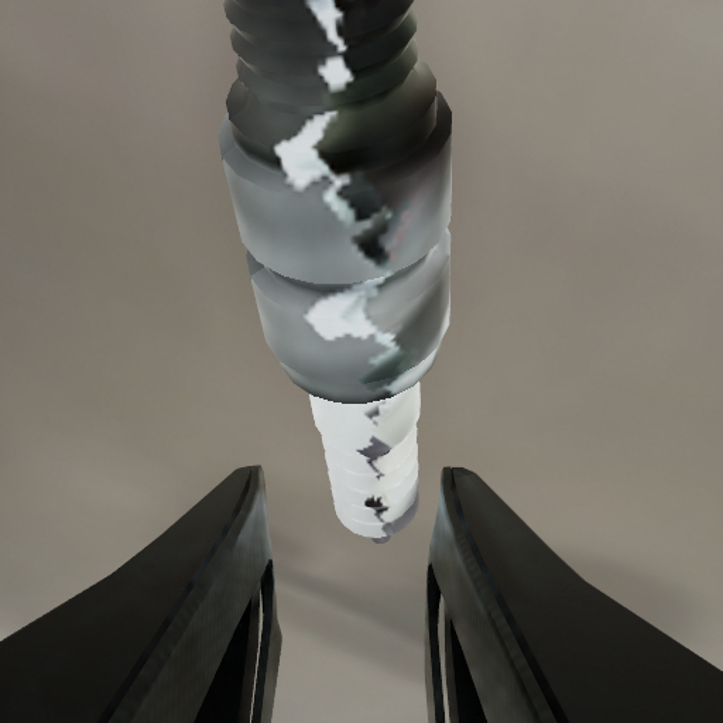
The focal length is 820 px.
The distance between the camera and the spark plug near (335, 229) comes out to 6 cm.
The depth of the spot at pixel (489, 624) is 6 cm.
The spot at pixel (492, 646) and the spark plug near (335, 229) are 3 cm apart.
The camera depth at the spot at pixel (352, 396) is 8 cm.
